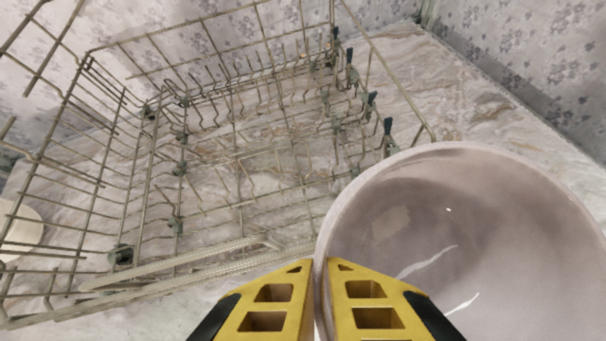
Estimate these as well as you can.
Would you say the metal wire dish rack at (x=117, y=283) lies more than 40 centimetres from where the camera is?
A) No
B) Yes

A

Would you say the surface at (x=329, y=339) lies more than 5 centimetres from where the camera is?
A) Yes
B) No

A

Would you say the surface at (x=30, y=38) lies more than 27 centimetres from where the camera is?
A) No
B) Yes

B

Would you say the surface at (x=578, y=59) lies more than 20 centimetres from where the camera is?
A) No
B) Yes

B

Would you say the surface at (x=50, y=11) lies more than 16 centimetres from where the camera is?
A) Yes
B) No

A

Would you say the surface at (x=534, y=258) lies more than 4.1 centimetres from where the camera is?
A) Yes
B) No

A

